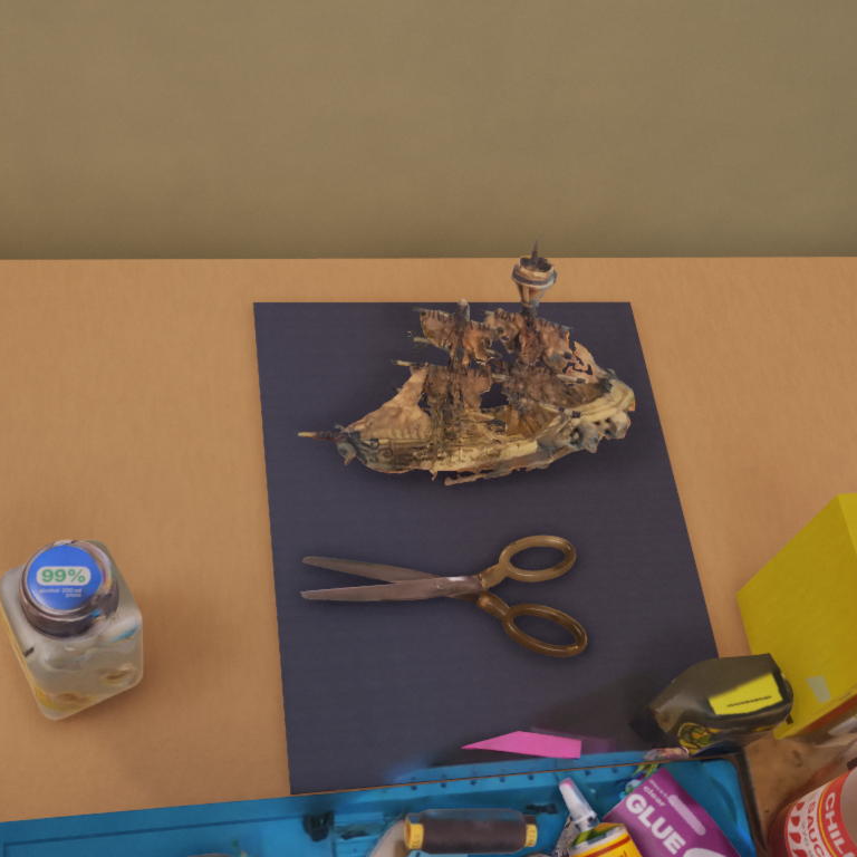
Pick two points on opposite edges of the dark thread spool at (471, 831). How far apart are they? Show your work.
Actual span ~ 6.5 cm
Opposite edges: (403, 831), (537, 831)
Apparent span = 537 - 403 = 134 px
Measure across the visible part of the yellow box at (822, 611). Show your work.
Actual span ~ 8.9 cm
Opposite edges: (796, 533), (854, 706)
Apparent span = sqrt((854 - 796)**2 + (706 - 533)**2) = 182 px
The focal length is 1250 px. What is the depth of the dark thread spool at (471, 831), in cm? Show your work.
Distance = focal length * actual span / apparent span = 1250 * 6.5 / 134 = 60.6 cm
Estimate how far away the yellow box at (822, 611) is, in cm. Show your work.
Distance = focal length * actual span / apparent span = 1250 * 8.9 / 182 = 61.1 cm
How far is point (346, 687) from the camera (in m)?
0.64
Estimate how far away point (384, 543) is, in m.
0.68
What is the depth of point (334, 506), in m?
0.69
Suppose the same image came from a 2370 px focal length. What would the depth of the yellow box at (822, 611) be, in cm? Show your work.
Distance = focal length * actual span / apparent span = 2370 * 8.9 / 182 = 115.9 cm
